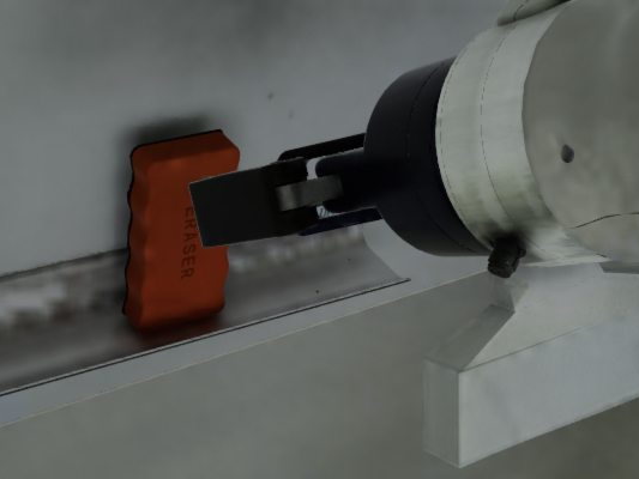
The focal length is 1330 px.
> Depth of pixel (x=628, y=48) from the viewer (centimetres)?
about 37.2 cm
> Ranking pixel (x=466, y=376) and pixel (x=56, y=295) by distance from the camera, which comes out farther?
pixel (x=56, y=295)
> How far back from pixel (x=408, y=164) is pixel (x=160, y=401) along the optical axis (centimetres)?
about 39.1 cm
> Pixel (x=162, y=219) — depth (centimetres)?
about 70.0 cm
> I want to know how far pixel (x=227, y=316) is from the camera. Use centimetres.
about 76.2 cm
